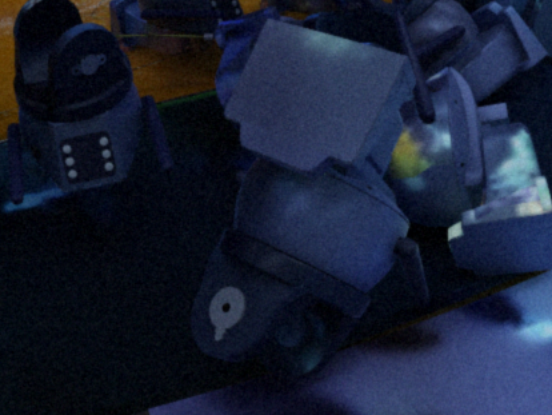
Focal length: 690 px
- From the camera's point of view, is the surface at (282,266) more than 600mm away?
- Nope.
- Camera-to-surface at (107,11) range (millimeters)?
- Estimated at 954mm.
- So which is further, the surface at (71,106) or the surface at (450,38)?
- The surface at (450,38) sits farther back.
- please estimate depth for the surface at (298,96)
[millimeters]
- Around 379mm.
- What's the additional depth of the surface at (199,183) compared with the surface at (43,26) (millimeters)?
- It's 97mm deeper.
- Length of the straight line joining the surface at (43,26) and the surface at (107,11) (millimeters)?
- The distance is about 423mm.
